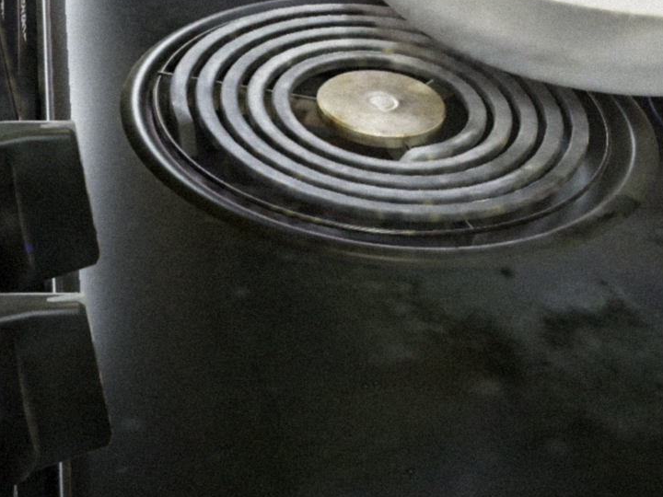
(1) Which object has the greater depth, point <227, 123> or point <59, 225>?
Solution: Point <227, 123>, by depth.
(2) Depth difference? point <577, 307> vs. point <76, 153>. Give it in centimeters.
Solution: It's 41.0 centimeters deeper.
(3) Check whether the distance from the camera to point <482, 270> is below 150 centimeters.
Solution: Yes
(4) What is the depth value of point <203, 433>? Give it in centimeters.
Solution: That's 90.9 centimeters.
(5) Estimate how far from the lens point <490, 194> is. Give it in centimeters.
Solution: It's 106.3 centimeters away.
